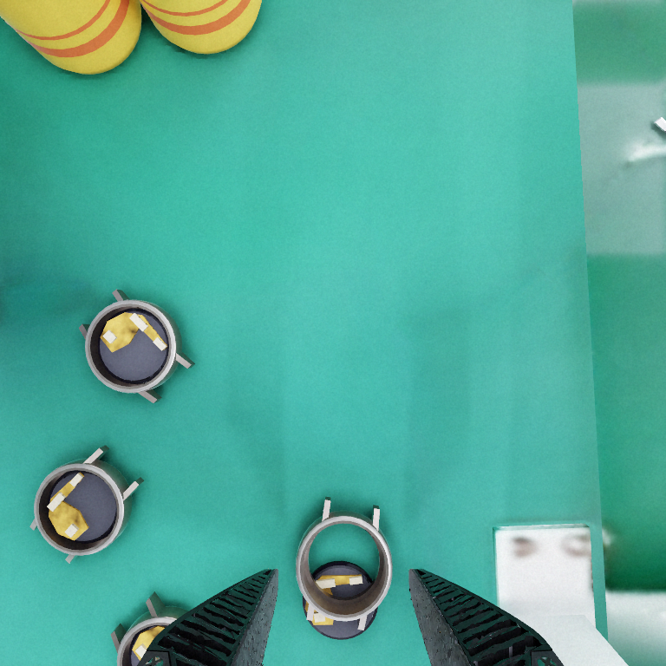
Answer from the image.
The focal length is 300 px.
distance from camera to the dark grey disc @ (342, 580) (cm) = 14.2
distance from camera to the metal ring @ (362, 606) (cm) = 13.5
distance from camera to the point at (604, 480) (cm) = 14.4
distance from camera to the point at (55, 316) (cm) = 14.9
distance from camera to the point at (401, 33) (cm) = 14.5
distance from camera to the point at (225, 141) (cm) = 14.7
